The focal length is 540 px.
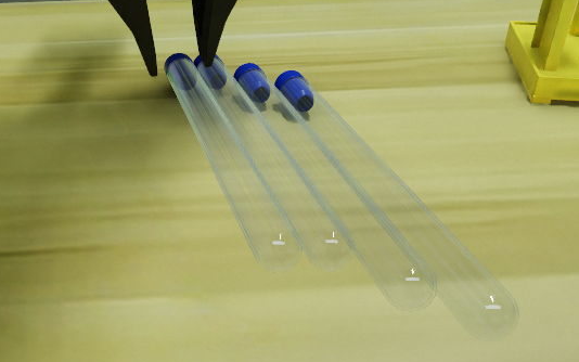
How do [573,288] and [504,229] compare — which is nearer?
[573,288]

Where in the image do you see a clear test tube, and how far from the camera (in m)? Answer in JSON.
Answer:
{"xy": [258, 206], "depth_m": 0.177}

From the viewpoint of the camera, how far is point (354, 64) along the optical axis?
314 mm

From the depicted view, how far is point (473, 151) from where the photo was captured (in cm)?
23.5

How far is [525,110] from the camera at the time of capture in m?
0.266

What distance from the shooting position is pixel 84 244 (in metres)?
0.186

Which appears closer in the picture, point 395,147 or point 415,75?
point 395,147

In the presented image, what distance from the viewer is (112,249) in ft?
0.602

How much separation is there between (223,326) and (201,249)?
0.035 metres

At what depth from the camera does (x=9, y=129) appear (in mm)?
254

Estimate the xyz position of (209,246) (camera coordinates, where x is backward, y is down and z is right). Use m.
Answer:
(-0.185, 0.022, -0.027)

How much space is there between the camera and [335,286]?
0.556 feet

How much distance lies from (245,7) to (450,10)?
0.148 meters

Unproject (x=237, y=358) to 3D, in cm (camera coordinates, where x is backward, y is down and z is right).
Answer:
(-14.7, 4.8, -1.4)

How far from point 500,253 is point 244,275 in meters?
0.085

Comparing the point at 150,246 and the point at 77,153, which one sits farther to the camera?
the point at 77,153

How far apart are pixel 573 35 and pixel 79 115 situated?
27.1 centimetres

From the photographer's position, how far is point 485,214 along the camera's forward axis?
0.654 ft
